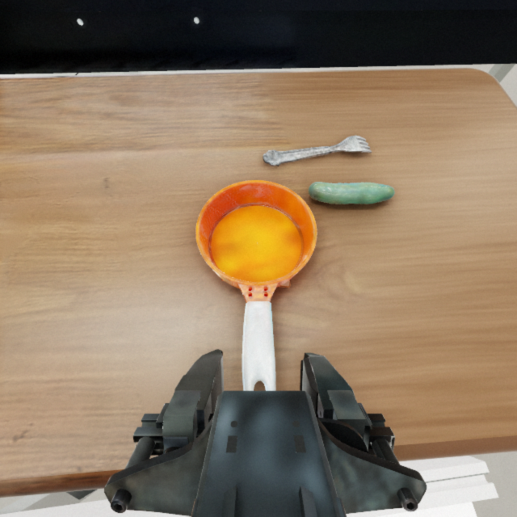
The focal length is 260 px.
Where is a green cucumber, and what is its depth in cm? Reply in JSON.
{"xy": [348, 195], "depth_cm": 22.4}
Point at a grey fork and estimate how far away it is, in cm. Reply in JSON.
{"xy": [355, 144], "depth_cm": 26.1}
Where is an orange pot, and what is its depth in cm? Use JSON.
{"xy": [256, 252], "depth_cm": 21.4}
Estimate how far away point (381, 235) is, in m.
0.226
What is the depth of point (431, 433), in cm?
16.6
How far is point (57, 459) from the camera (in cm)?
15.7
